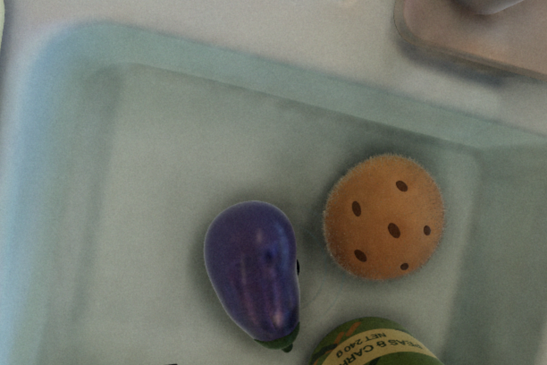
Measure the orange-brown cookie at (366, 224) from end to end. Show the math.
True size: about 5.7 cm
Endpoints: (324, 240), (444, 197)
Apparent size = sqrt((444 - 324)^2 + (240 - 197)^2) = 127 px
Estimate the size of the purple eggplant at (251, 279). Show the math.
True size: about 6.4 cm
Endpoints: (246, 201), (256, 343)
Apparent size = sqrt((256 - 246)^2 + (343 - 201)^2) = 142 px
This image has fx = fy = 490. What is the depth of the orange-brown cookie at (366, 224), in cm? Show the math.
Distance = focal length * true size / apparent size = 490 * 5.7 / 127 = 22.0 cm
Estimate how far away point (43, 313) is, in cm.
20.0
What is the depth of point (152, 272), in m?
0.222
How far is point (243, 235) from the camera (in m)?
0.190
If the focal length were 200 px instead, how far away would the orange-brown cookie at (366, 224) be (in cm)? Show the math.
Distance = focal length * true size / apparent size = 200 * 5.7 / 127 = 9.0 cm
